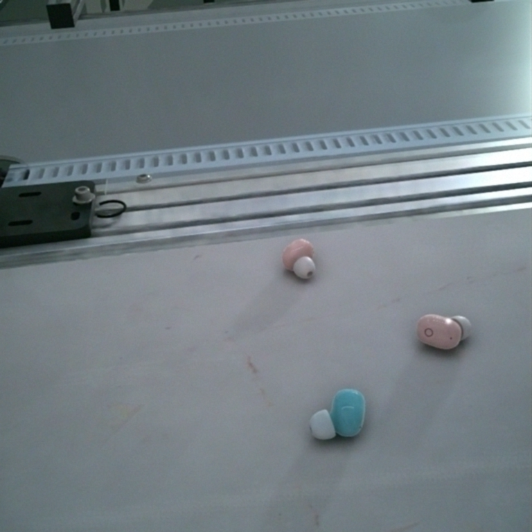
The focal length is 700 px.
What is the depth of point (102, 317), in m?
0.38
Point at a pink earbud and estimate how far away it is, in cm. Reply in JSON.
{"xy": [435, 332], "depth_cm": 33.6}
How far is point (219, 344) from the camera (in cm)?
35.6
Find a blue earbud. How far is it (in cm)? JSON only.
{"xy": [354, 404], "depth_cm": 29.5}
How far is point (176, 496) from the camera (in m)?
0.28
